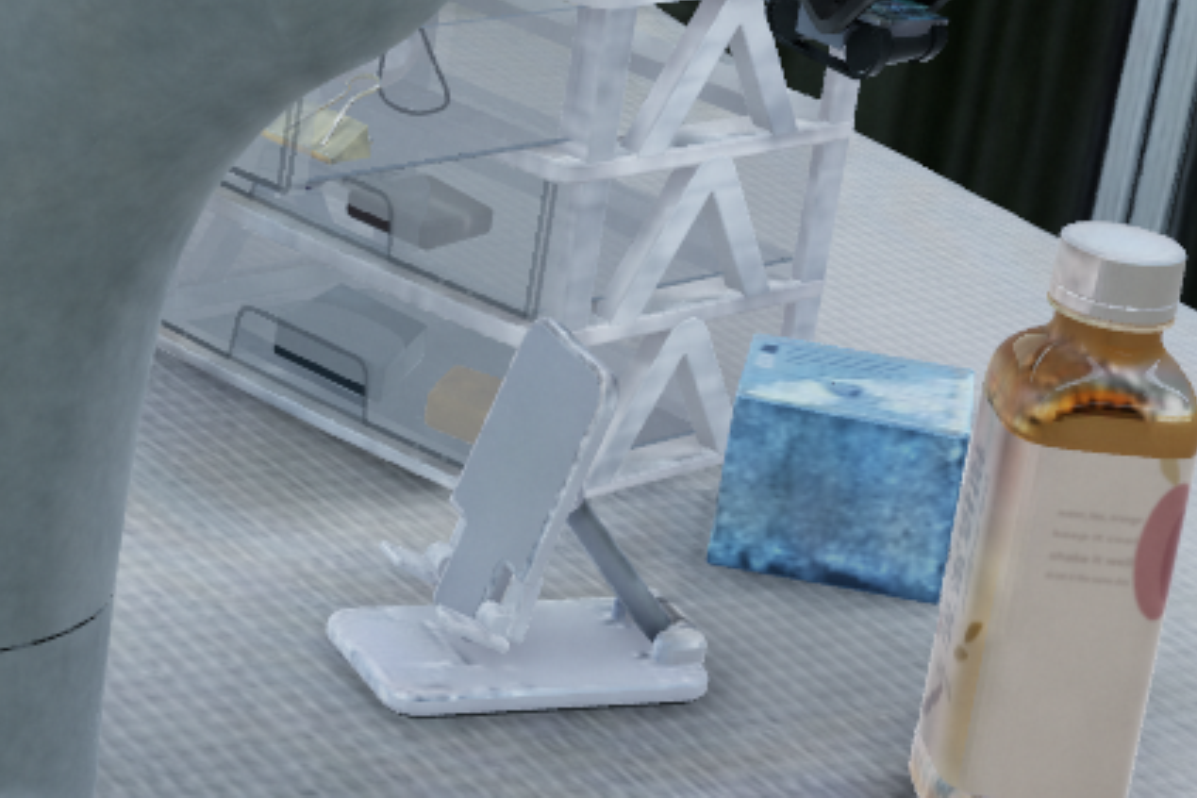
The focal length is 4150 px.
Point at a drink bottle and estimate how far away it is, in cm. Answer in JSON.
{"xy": [1051, 700], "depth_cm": 122.3}
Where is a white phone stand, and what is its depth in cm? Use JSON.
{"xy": [541, 445], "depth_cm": 127.6}
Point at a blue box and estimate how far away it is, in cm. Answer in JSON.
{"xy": [819, 425], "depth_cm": 140.4}
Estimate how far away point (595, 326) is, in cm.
142.8
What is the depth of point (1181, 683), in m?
1.393
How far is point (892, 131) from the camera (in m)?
2.277
